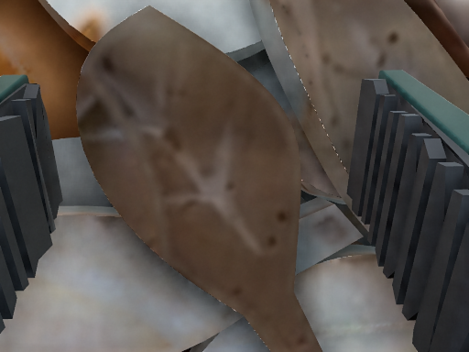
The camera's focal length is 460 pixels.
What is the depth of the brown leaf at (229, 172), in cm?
9.2
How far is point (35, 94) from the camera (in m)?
0.070
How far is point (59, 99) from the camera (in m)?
0.120
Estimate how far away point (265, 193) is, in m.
0.093
